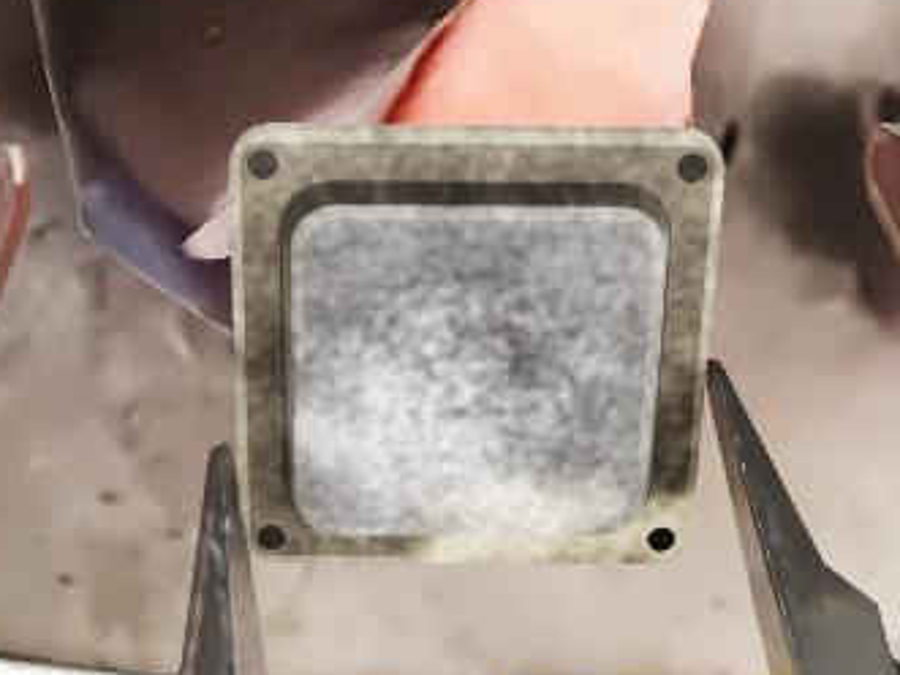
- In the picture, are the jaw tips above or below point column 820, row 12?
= below
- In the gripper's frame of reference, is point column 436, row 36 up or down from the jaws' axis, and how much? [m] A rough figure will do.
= 0.04 down
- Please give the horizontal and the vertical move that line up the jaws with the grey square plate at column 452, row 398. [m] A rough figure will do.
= 0.00 right / 0.05 down
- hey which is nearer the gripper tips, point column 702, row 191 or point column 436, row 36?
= point column 702, row 191
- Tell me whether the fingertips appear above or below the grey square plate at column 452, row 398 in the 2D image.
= above
